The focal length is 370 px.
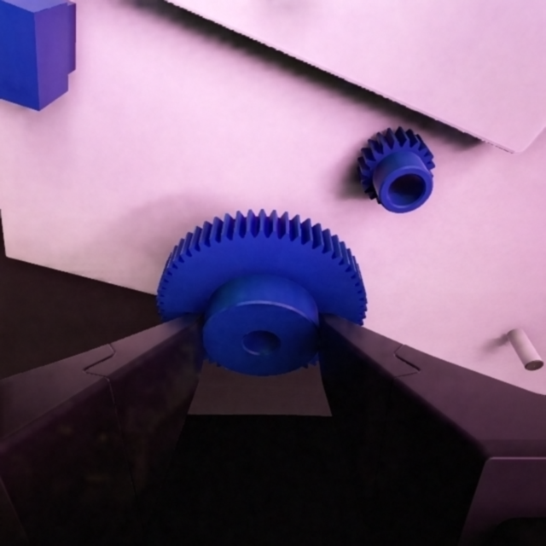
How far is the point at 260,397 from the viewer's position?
0.782 feet

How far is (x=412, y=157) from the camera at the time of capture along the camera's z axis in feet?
0.357

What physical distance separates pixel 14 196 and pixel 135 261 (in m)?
0.047

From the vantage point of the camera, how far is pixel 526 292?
165 millimetres

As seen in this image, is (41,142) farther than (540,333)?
No

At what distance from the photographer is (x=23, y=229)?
0.475ft

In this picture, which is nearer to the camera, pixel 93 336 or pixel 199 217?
pixel 199 217

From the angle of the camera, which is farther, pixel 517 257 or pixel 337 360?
pixel 517 257

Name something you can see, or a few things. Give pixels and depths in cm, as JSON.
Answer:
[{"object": "large blue gear", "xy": [280, 263], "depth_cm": 9.9}]

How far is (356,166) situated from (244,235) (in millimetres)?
54

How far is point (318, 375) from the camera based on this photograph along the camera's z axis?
0.728ft

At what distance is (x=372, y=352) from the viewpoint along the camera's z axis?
6.9 centimetres

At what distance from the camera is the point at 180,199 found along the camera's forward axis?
13.5 centimetres

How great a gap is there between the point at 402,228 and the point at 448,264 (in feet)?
0.095

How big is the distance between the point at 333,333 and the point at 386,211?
0.225 feet

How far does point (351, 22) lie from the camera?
3.45 inches

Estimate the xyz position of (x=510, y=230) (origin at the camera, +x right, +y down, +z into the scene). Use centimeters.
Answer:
(9.1, -1.6, 14.3)

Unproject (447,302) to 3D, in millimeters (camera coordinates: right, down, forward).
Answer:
(79, 13, 169)
